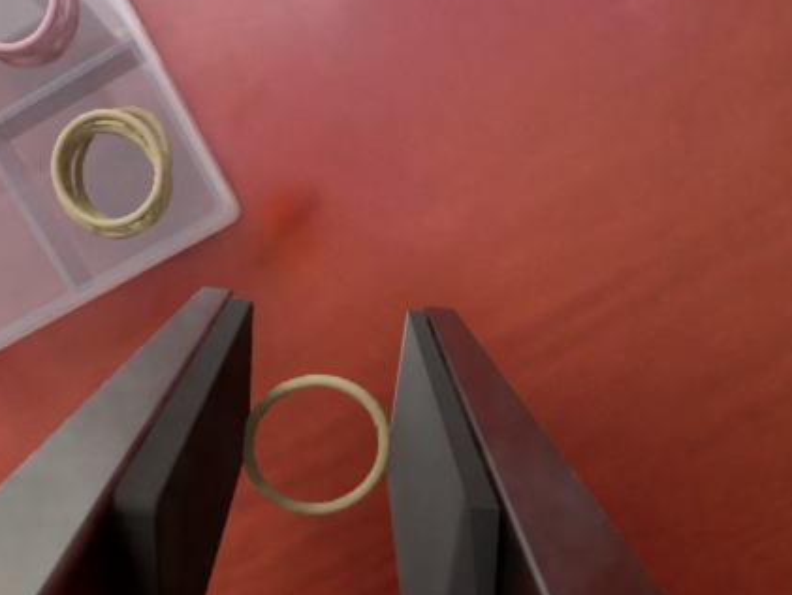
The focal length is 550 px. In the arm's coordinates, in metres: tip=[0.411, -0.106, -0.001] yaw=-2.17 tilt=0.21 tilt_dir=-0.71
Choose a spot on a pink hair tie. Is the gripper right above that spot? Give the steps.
Pink hair tie: at (27, 46)
Where the gripper would land: (321, 331)
Gap right in the image: about -0.054 m
Gap up in the image: about 0.048 m
Image right, in the arm's axes = (cos(yaw), sin(yaw)) = (cos(-2.17), sin(-2.17)) = (-0.564, -0.826)
Image up, in the arm's axes = (-sin(yaw), cos(yaw)) = (0.826, -0.564)
Move = gap right * image right + gap up * image up = -0.054 * (-0.564, -0.826) + 0.048 * (0.826, -0.564) = (0.070, 0.018) m
New position = tip + move = (0.411, -0.106) + (0.070, 0.018) = (0.481, -0.088) m
Distance to move = sqrt(0.070^2 + 0.018^2) = 0.072 m
Lined up (within 0.02 m)? 0.072 >= 0.02, so no
